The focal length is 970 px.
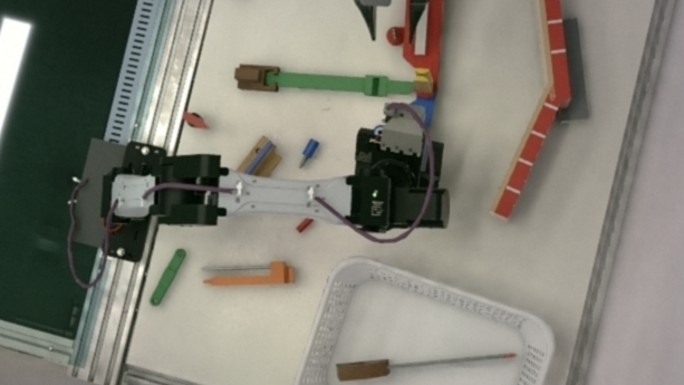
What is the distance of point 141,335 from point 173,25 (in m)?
0.531

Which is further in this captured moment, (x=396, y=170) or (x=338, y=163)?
(x=338, y=163)

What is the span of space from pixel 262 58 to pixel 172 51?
0.162 m

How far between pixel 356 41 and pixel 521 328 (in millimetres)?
534

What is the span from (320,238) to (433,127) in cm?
25.7

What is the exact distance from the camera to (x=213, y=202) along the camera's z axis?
4.051ft

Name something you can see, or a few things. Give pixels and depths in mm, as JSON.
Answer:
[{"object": "white plastic basket", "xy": [387, 307], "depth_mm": 1565}, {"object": "brown slotted block", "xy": [244, 75], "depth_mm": 1589}, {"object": "stepped wooden block", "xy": [262, 170], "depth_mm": 1613}]

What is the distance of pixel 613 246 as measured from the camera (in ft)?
5.055

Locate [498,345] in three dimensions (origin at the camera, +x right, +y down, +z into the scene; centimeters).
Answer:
(24.5, 24.0, 153.5)

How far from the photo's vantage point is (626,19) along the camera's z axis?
5.081 ft

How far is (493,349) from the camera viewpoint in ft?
5.039

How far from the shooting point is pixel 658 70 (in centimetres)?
155.2

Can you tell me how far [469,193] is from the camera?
1.566m

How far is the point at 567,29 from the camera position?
60.67 inches

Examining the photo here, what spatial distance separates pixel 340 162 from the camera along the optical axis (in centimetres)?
160.1

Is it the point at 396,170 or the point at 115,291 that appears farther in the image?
the point at 115,291

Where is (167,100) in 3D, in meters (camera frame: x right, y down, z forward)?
(-0.297, -0.156, 1.654)

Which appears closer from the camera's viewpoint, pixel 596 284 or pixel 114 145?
pixel 596 284
